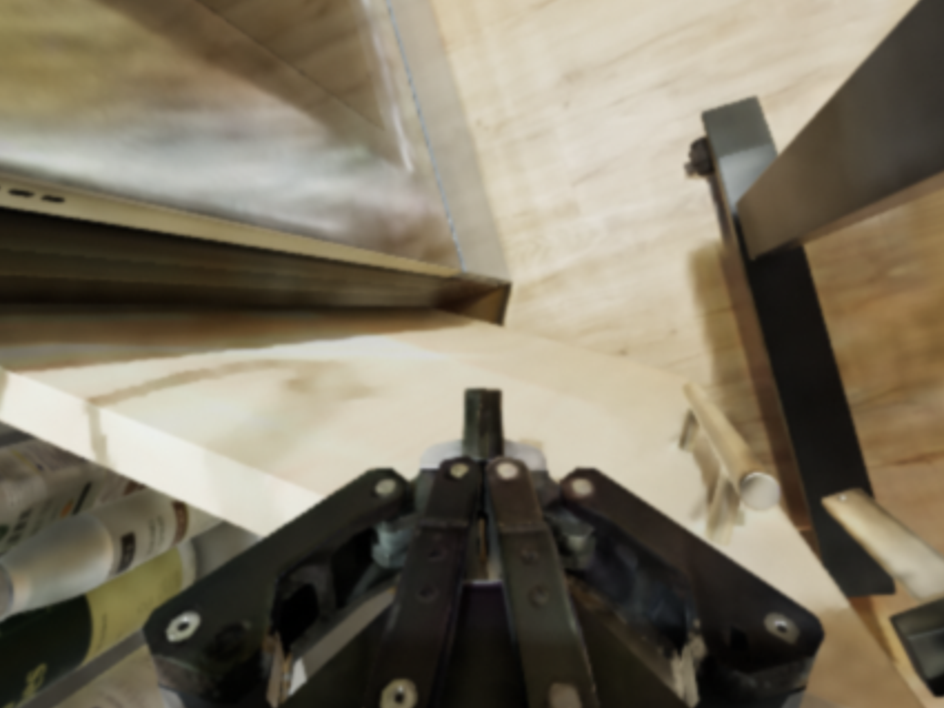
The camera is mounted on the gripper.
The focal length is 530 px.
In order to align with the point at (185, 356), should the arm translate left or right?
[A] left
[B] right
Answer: [A]
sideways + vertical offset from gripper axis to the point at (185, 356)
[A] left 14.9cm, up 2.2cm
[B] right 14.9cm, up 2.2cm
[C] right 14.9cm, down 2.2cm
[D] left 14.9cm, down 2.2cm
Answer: [D]
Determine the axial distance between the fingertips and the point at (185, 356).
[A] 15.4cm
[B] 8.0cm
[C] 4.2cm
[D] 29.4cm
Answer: [B]
